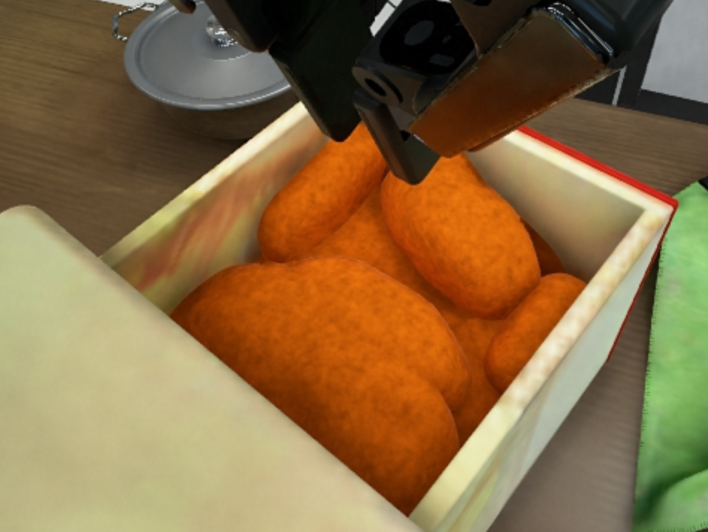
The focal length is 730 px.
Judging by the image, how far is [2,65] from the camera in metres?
0.407

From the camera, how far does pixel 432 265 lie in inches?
8.86

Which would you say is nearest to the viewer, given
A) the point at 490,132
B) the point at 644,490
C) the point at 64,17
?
the point at 490,132

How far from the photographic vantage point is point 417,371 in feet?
0.659

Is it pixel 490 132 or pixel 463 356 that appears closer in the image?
pixel 490 132

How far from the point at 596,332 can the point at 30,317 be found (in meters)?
0.147

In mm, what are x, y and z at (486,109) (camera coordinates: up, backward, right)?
(21, -96, 17)

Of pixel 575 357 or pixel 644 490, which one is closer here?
pixel 575 357

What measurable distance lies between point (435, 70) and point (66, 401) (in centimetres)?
10.6

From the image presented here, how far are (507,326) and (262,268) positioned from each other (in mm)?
75

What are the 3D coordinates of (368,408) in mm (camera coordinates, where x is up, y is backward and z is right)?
(-37, -194, 4)

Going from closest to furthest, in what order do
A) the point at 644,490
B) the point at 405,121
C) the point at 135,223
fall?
the point at 405,121 < the point at 644,490 < the point at 135,223

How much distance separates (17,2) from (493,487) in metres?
0.406

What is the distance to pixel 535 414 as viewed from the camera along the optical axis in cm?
18.8

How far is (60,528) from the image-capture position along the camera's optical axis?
0.477 ft

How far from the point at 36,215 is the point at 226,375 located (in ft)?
0.239

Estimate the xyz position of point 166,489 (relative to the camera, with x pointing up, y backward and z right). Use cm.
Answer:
(-4.4, -14.8, -3.7)

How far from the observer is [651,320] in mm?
281

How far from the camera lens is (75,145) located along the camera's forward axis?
366 mm

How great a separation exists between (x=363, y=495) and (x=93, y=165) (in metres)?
0.266

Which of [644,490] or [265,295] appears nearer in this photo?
[265,295]

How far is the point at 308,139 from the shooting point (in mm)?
241

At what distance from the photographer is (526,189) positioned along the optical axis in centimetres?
23.0
